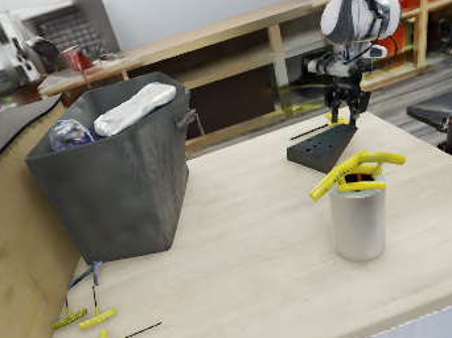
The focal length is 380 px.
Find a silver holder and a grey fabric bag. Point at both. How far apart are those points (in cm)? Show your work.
Silver holder: at (353, 233), depth ≈ 70.0 cm
Grey fabric bag: at (130, 210), depth ≈ 85.5 cm
Difference across the image ≈ 44.8 cm
Depth difference = 85.5 - 70.0 = 15.5 cm
Straight-line distance = √(difference across the image² + depth difference²) = √(44.8² + 15.5²) = 47.4 cm
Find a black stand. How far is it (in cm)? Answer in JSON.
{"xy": [315, 153], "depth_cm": 102.3}
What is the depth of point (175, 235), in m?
0.960
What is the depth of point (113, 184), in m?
0.818
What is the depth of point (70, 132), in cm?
81.0
